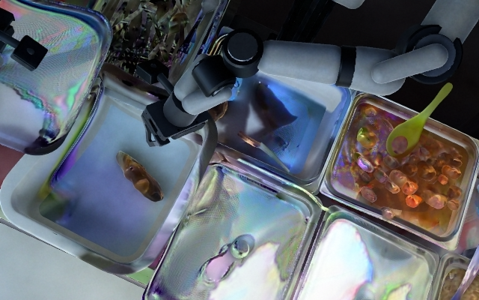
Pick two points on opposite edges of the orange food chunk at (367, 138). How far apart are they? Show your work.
True span: about 4.6 cm
Edge pixels: (359, 130), (374, 145)
Span in pixels = sqrt((374 - 359)^2 + (145 - 130)^2) = 21 px
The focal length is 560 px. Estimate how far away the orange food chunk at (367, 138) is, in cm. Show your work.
Depth = focal length * true span / span in pixels = 560 * 4.6 / 21 = 122.7 cm
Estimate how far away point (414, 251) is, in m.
1.136
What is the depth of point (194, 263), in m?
1.047
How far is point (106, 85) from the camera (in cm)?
114.3
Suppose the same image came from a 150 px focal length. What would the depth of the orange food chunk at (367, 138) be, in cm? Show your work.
Depth = focal length * true span / span in pixels = 150 * 4.6 / 21 = 32.9 cm
